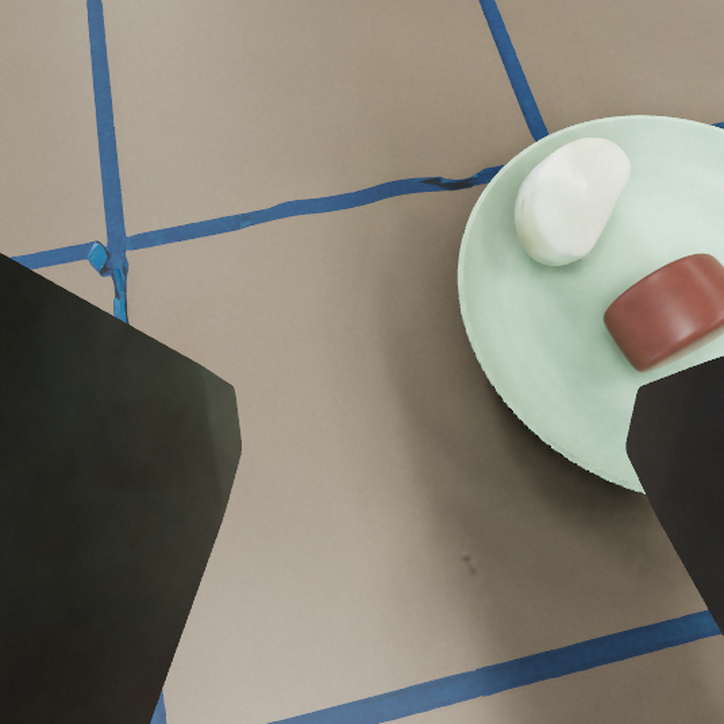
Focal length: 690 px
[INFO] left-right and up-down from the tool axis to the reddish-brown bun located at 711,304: 13 cm to the right and 8 cm down
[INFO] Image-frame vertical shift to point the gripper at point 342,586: Down
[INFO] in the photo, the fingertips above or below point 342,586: Above
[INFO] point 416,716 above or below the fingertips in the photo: Below
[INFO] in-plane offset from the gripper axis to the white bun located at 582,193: 9 cm to the right and 4 cm down
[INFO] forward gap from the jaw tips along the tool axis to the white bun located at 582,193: 23 cm
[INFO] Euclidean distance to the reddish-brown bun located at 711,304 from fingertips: 24 cm
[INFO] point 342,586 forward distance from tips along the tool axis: 12 cm
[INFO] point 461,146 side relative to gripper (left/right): Right
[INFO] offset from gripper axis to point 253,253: 8 cm to the left and 8 cm down
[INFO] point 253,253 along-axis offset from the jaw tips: 25 cm
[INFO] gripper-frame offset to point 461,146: 4 cm to the right, 4 cm down and 31 cm forward
